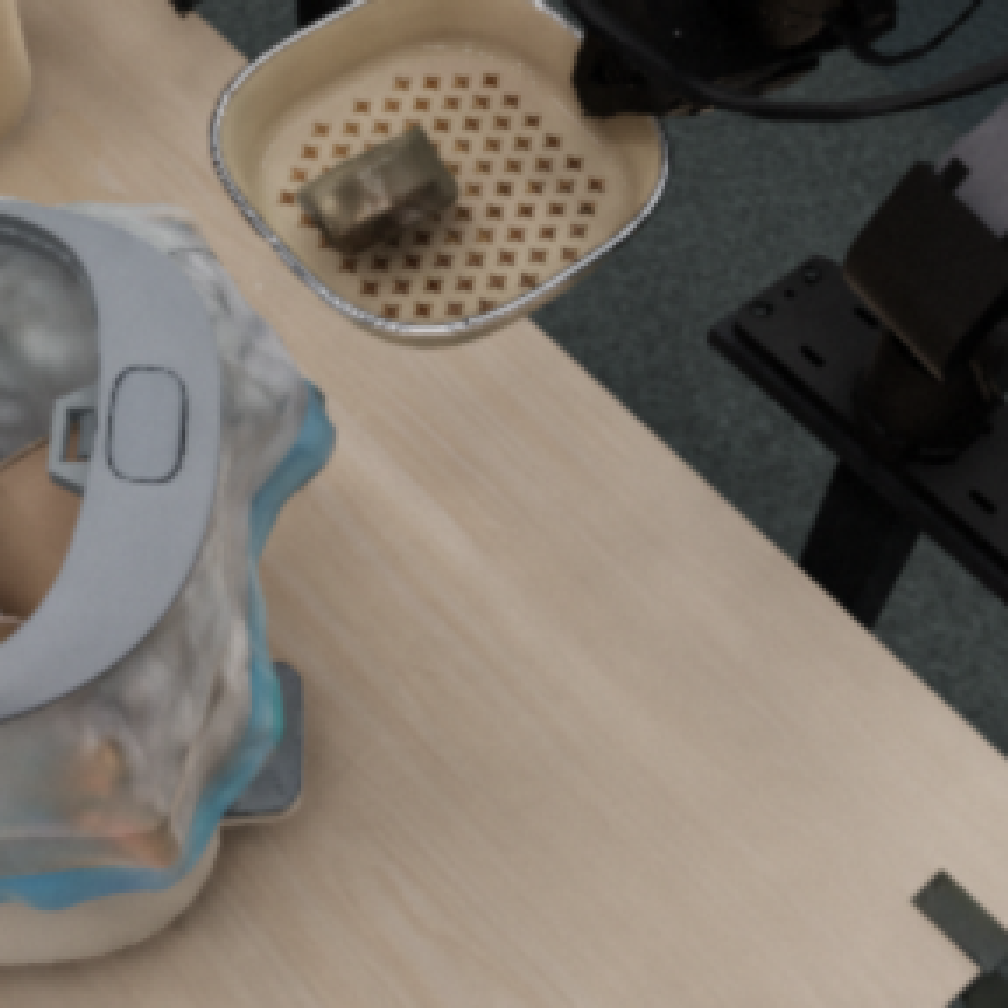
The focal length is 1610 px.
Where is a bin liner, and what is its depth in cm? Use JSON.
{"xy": [201, 677], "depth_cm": 48.5}
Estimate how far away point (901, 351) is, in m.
0.729
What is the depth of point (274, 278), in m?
0.831
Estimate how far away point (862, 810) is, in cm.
69.3
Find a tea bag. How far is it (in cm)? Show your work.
Pixel: (411, 187)
Edge pixels: (315, 226), (444, 162)
Apparent span = √((444 − 315)² + (226 − 162)²) = 144 px
Physical span ≈ 5.0 cm
Depth = focal length × physical span / apparent span = 1610 × 5.0 / 144 = 55.9 cm
